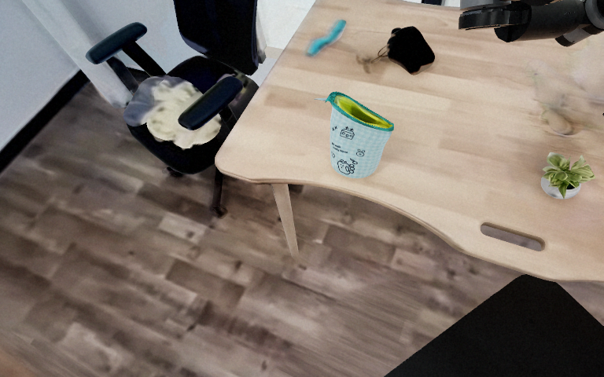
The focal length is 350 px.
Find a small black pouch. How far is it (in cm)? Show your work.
Position in the image: (404, 42)
Edge pixels: (386, 43), (434, 56)
Apparent size = sqrt((434 - 386)^2 + (56 - 43)^2) = 50 px
Real size: about 14.1 cm
Depth = focal length * real size / apparent size = 350 * 14.1 / 50 = 98.7 cm
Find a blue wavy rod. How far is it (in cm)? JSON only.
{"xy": [335, 36], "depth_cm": 106.7}
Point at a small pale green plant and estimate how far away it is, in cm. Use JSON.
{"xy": [552, 180], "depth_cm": 67.2}
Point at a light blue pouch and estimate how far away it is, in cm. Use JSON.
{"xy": [355, 120], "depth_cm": 68.1}
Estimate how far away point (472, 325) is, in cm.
94.7
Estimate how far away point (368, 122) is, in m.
0.73
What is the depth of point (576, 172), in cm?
67.7
